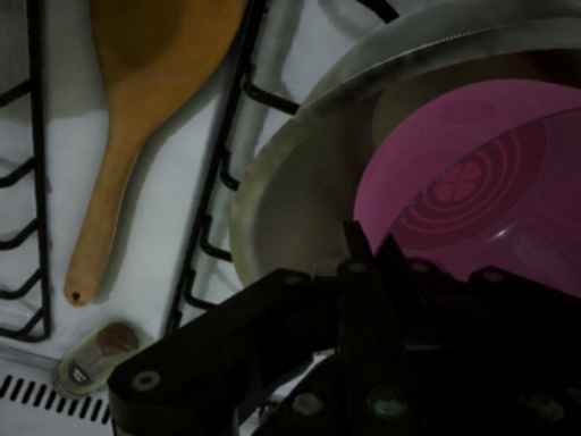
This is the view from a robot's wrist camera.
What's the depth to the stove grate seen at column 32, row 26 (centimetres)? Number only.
23.1
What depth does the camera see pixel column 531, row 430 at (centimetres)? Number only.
6.9
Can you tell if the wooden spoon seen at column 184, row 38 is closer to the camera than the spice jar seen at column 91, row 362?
Yes.
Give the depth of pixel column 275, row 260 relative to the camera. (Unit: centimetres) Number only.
19.1
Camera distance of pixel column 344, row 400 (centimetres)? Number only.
8.3
